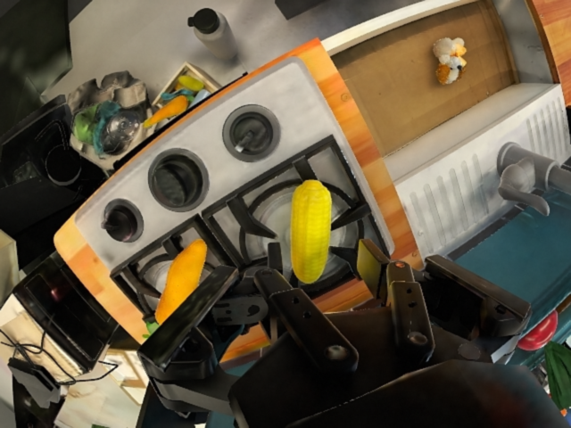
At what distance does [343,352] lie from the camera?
0.212 feet

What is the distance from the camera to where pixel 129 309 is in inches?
12.01

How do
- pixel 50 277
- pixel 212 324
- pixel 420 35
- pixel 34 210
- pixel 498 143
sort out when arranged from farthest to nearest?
pixel 34 210 > pixel 50 277 > pixel 420 35 > pixel 498 143 > pixel 212 324

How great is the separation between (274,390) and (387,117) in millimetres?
339

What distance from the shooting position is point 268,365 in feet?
0.23

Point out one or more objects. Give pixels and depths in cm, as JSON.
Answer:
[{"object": "yellow corn", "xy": [305, 262], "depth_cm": 21.5}, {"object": "small plush dog", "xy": [449, 57], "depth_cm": 26.5}, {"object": "grey faucet", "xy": [555, 176], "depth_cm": 17.4}, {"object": "stove knob", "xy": [170, 177], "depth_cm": 21.1}]

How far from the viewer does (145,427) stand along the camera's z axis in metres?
0.20

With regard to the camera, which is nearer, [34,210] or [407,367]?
[407,367]

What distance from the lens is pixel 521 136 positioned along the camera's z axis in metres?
0.24

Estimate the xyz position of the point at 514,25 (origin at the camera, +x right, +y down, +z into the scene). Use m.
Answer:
(0.340, -0.280, 0.233)

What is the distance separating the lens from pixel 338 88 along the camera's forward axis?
0.22m

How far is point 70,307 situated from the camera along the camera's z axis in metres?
0.46

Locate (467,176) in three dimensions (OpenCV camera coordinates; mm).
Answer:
(207, -42, 261)

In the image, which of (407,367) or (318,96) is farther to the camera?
(318,96)

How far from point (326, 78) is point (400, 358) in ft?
0.73

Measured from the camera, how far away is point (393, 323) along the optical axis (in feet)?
0.27

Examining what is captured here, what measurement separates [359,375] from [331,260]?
0.21m

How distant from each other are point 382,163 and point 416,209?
0.224 feet
